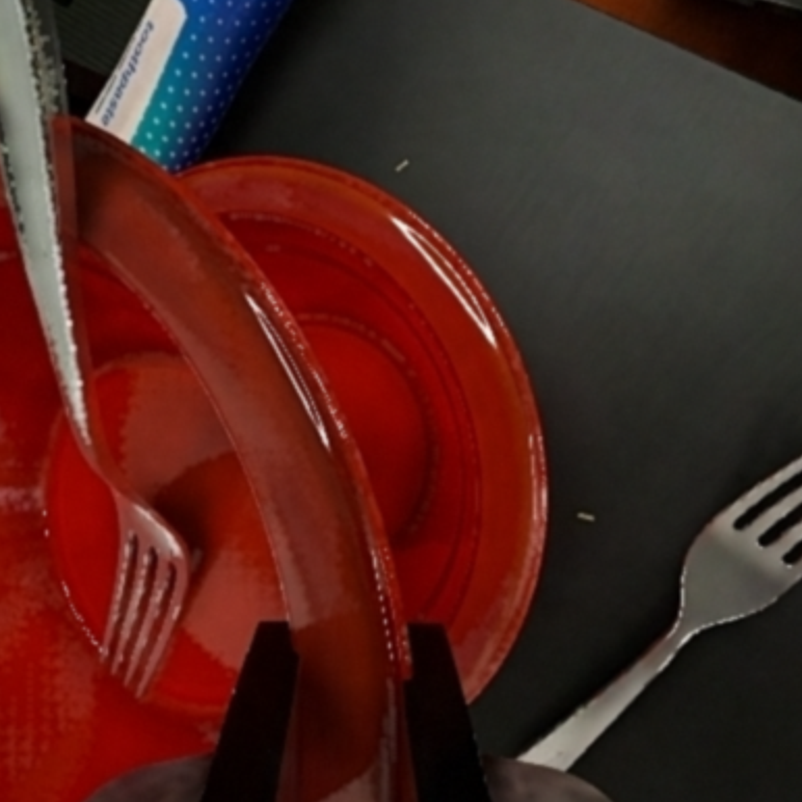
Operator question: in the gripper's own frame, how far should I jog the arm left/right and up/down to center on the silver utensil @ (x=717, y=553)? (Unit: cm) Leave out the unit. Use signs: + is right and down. (10.0, 1.1)
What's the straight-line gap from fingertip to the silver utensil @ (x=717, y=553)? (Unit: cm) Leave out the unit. 12.9
